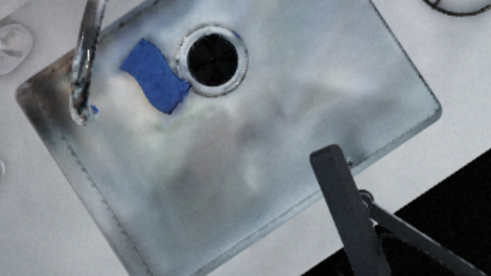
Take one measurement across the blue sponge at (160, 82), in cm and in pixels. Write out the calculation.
Actual span ≈ 11.6 cm
Opposite edges: (131, 51), (179, 102)
Span in the image = √((179 − 131)² + (102 − 51)²) = 70 px
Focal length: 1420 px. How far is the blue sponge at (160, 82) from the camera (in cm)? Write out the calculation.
Depth = focal length × actual span ÷ span in the image = 1420 × 11.6 ÷ 70 = 235.3 cm
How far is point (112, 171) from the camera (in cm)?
239.2
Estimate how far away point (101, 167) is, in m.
2.393
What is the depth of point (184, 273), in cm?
237.6
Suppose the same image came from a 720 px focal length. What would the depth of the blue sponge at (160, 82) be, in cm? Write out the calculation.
Depth = focal length × actual span ÷ span in the image = 720 × 11.6 ÷ 70 = 119.3 cm
